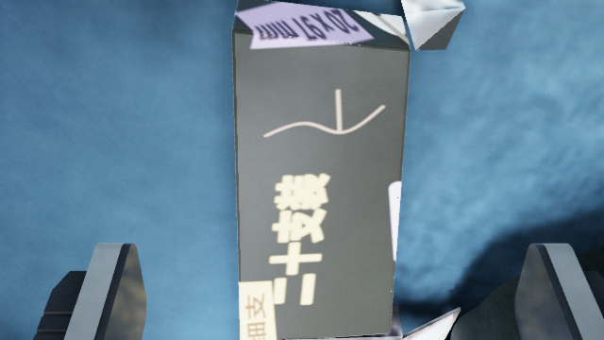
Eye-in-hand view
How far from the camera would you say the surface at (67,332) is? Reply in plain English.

The distance from the camera to the surface at (67,332) is 11.8 cm.

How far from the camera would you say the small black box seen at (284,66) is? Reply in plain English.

The distance from the camera to the small black box seen at (284,66) is 16.9 cm.

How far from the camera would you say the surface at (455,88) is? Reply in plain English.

The distance from the camera to the surface at (455,88) is 19.6 cm.

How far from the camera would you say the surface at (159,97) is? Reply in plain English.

The distance from the camera to the surface at (159,97) is 19.8 cm.

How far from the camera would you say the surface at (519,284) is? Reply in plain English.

The distance from the camera to the surface at (519,284) is 14.6 cm.

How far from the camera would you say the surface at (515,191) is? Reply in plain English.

The distance from the camera to the surface at (515,191) is 21.8 cm.

